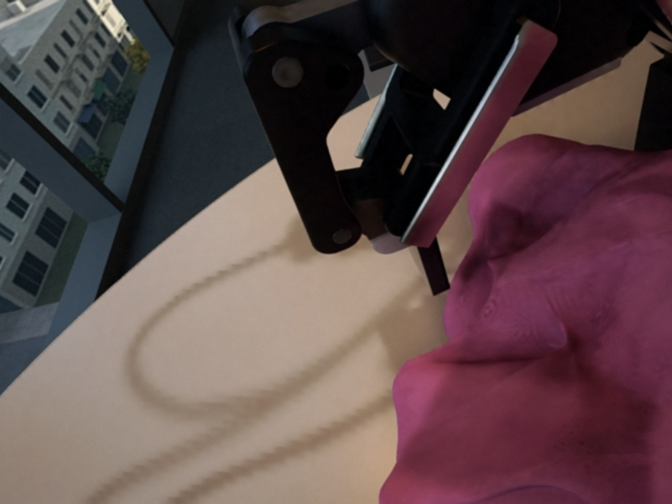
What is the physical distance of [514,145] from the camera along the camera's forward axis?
178 mm

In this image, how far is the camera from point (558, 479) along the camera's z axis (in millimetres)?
68

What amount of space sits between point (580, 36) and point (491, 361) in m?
0.080

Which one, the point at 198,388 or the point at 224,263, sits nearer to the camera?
the point at 198,388

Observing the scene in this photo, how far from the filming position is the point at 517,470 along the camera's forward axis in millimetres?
72

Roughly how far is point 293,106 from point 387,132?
0.148 ft

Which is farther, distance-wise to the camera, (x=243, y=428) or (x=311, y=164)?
(x=243, y=428)

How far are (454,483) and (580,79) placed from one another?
0.098 meters

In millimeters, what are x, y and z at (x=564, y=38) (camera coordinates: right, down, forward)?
(52, -48, 103)

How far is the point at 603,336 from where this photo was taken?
0.091m

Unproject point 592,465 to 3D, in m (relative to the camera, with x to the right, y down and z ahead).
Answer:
(0.038, 0.032, 0.068)

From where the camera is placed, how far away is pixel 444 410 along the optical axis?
105 millimetres

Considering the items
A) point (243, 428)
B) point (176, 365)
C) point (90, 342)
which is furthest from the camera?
point (90, 342)

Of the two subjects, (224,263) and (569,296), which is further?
(224,263)

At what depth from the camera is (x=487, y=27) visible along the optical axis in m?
0.097

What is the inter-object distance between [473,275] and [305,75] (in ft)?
0.316

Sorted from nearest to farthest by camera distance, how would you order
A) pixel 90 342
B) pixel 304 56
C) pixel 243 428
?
pixel 304 56 → pixel 243 428 → pixel 90 342

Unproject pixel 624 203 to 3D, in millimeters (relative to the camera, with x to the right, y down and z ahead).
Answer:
(63, -11, 100)

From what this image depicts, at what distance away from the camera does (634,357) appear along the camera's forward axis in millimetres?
79

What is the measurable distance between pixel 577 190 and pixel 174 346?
0.575 ft

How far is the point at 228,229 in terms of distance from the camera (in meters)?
0.250

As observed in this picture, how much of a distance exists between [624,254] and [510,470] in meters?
0.051

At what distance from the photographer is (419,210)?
116 millimetres
